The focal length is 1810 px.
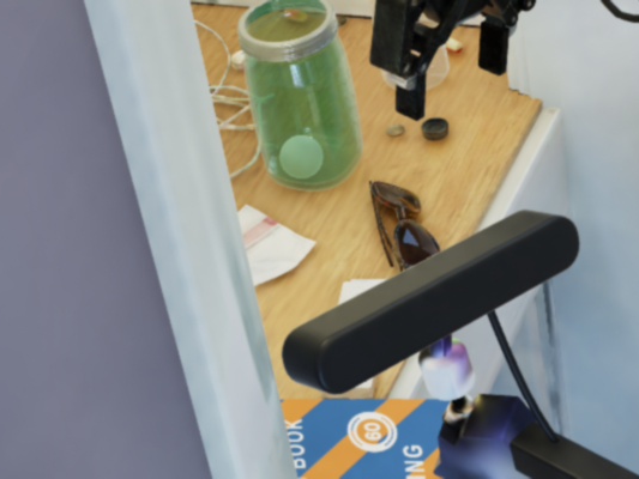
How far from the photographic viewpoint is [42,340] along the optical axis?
2.438 ft

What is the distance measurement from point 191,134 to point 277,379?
0.703m

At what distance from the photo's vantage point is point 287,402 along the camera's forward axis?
1391mm

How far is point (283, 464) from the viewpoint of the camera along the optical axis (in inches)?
37.18

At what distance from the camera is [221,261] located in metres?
0.845

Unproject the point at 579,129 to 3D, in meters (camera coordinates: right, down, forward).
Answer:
(0.248, -0.105, 1.729)

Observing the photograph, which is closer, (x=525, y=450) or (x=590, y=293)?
(x=525, y=450)

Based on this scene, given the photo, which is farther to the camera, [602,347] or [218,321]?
[602,347]

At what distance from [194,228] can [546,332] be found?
3.830 ft

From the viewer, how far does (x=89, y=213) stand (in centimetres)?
76.3

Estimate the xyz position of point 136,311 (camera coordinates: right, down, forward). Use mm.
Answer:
(-82, 33, 811)

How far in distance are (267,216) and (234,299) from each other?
2.600 ft

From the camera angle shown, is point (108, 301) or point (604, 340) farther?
point (604, 340)

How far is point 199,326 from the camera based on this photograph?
838 millimetres

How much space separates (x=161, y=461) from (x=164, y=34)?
212 millimetres

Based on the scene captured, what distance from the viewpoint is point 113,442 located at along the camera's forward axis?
0.809 m

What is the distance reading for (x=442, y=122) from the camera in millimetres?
1708
